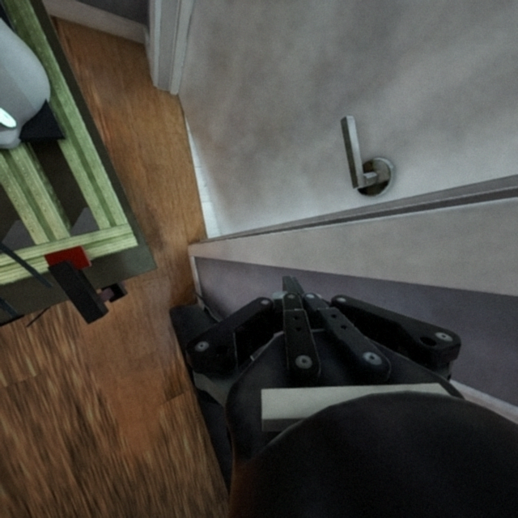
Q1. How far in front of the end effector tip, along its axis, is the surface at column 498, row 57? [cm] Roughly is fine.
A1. 11 centimeters

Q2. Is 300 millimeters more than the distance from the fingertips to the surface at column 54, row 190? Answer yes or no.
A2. no

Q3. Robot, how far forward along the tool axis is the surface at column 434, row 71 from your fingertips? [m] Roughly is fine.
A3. 0.16 meters

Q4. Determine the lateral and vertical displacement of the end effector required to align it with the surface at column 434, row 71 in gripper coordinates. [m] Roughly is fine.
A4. 0.22 meters right; 0.25 meters up

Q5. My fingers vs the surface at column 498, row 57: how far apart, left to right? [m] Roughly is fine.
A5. 0.25 meters right

